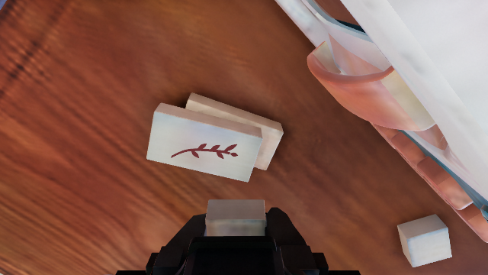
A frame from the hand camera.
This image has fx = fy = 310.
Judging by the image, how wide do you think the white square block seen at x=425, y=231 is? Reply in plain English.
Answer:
Something like 3 cm.
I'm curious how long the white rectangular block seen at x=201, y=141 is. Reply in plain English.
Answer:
About 6 cm, I think.
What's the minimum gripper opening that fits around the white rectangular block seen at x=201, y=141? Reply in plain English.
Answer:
roughly 3 cm
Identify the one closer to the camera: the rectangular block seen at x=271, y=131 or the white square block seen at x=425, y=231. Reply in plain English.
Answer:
The rectangular block, I think.
